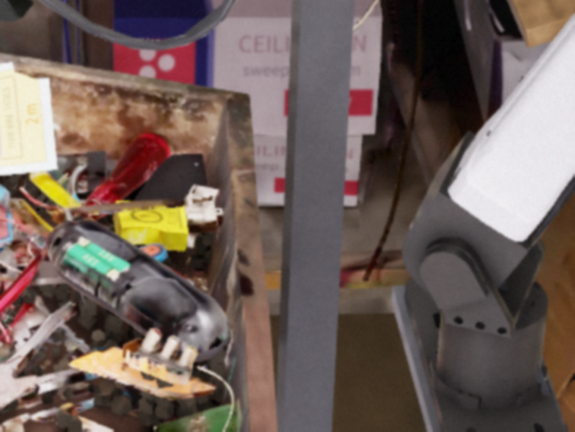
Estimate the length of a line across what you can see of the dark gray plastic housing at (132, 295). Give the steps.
True size: about 4.7 cm
Edges: (119, 316), (156, 260)
Apparent size = sqrt((156 - 119)^2 + (316 - 260)^2) = 67 px
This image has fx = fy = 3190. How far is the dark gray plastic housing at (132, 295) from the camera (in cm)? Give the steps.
Depth = focal length * true size / apparent size = 3190 * 4.7 / 67 = 223.8 cm
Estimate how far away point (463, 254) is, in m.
1.826
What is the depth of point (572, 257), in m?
3.128
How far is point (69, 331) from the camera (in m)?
2.287
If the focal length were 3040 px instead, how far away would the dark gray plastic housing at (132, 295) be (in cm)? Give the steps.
Depth = focal length * true size / apparent size = 3040 * 4.7 / 67 = 213.3 cm
